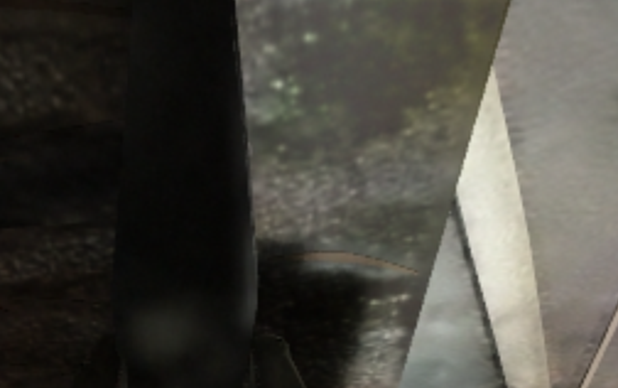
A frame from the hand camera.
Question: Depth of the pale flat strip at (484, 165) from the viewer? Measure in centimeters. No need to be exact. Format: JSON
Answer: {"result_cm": 22}

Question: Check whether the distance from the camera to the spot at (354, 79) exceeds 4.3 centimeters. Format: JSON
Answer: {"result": true}

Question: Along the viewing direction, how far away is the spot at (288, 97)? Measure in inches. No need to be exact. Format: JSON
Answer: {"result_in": 4}

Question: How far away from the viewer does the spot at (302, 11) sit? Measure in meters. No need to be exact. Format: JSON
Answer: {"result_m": 0.08}

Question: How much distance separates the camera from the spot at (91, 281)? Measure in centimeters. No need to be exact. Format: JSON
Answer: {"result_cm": 11}

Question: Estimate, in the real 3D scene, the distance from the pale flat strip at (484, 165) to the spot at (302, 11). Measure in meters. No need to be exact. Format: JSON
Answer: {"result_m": 0.15}

